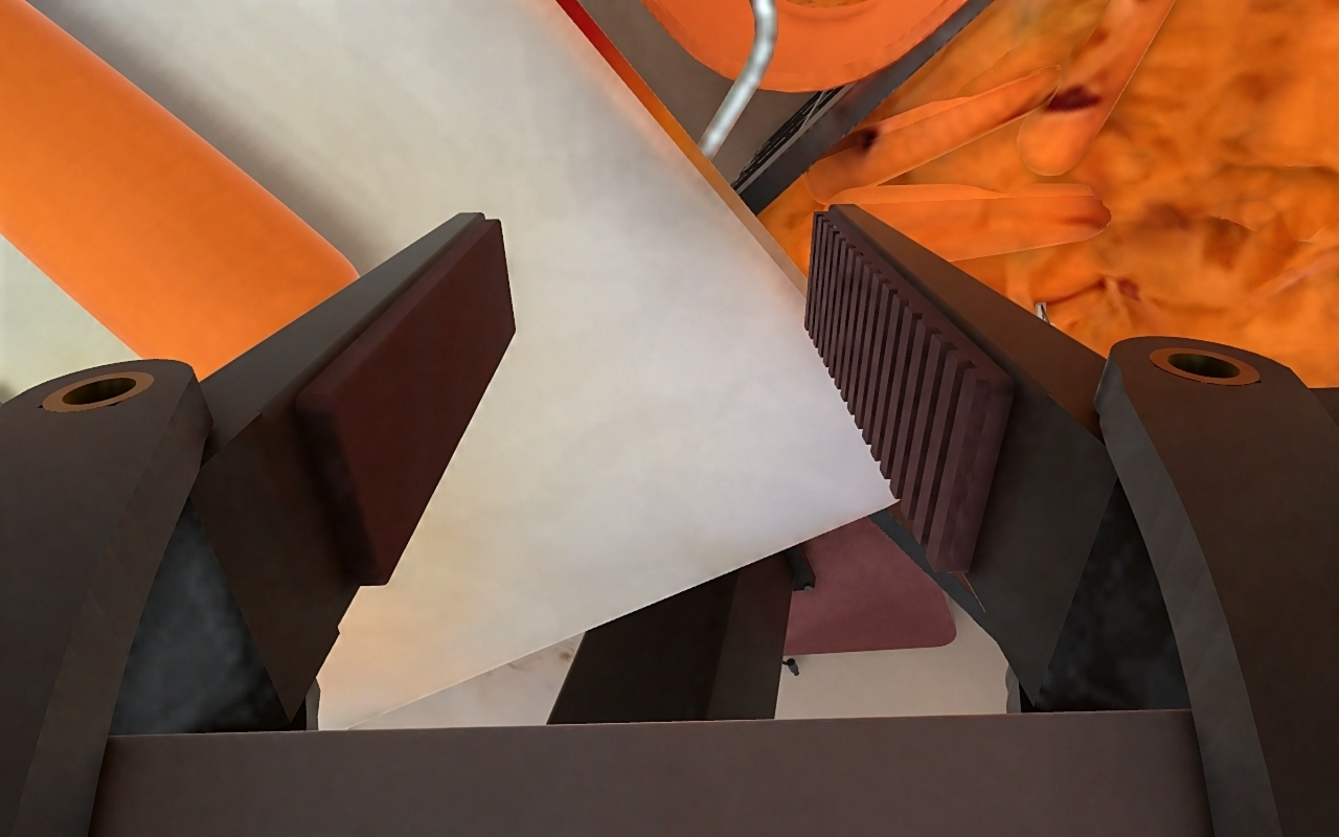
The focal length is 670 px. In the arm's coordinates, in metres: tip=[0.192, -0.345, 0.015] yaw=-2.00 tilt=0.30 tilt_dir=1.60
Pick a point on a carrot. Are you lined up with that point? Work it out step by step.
Carrot: at (933, 137)
Going straight down, the gripper lands at: (711, 190)
Gap right in the picture ≈ 0.070 m
Gap up in the picture ≈ -0.035 m, after correcting for the viewing angle (in raw pixels, the point is above the landing spot)
Picture right, in the arm's axes = (cos(yaw), sin(yaw)) = (cos(-2.00), sin(-2.00)) = (-0.416, -0.909)
Picture up, in the arm's axes = (-sin(yaw), cos(yaw)) = (0.909, -0.416)
Move = gap right · picture right + gap up · picture up = 0.070 · (-0.416, -0.909) + (-0.035) · (0.909, -0.416) = (-0.061, -0.049) m
Goal = tip + move = (0.192, -0.345) + (-0.061, -0.049) = (0.131, -0.394) m
Length of the move = √((-0.061)² + (-0.049)²) = 0.078 m
Lined up (within 0.02 m)? 0.078 ≥ 0.02, so no
